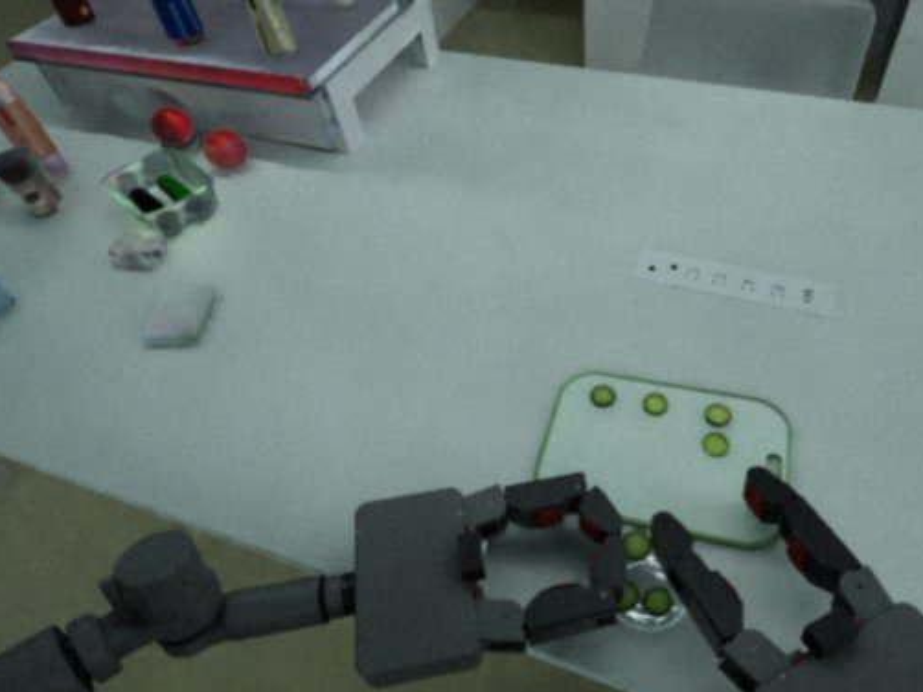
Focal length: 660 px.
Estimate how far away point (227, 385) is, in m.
0.92
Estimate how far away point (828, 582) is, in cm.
64.1
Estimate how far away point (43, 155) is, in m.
1.23
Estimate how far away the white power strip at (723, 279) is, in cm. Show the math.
Actual size ≈ 29.1 cm
Endpoints: (636, 262), (832, 301)
Apparent size = √((832 - 636)² + (301 - 262)²) = 200 px
Depth = focal length · actual size / apparent size = 660 · 29.1 / 200 = 96.0 cm
